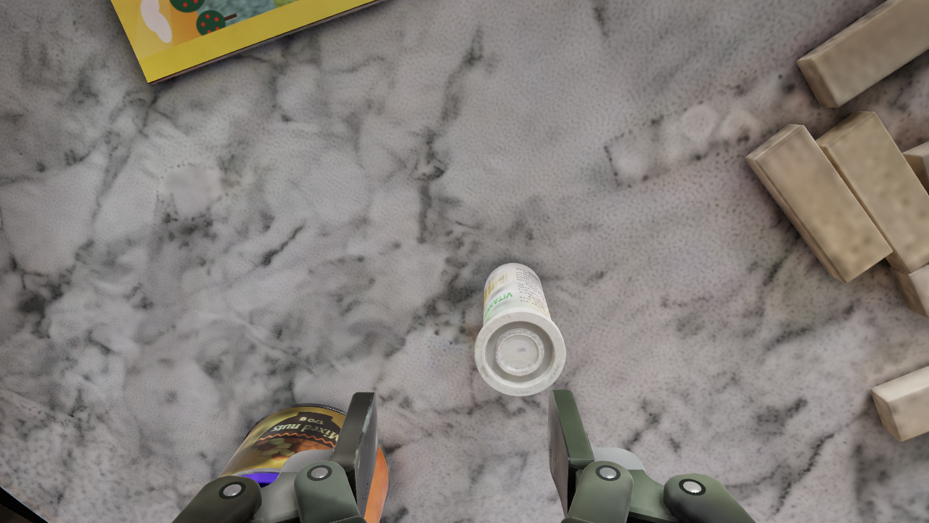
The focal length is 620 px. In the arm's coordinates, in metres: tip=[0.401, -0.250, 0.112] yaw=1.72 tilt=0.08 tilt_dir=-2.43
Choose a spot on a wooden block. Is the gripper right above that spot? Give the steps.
Wooden block: pixel (801, 200)
Where the gripper would land: (474, 293)
Gap right in the picture ≈ 0.149 m
Gap up in the picture ≈ 0.051 m
Picture right, in the arm's axes = (cos(yaw), sin(yaw)) = (cos(1.72), sin(1.72)) = (-0.149, 0.989)
Picture up, in the arm's axes = (-sin(yaw), cos(yaw)) = (-0.989, -0.149)
Move = gap right · picture right + gap up · picture up = 0.149 · (-0.149, 0.989) + 0.051 · (-0.989, -0.149) = (-0.073, 0.140) m
New position = tip + move = (0.401, -0.250) + (-0.073, 0.140) = (0.328, -0.110) m
Distance to move = √((-0.073)² + 0.140²) = 0.158 m
Lined up (within 0.02 m)? 0.158 ≥ 0.02, so no
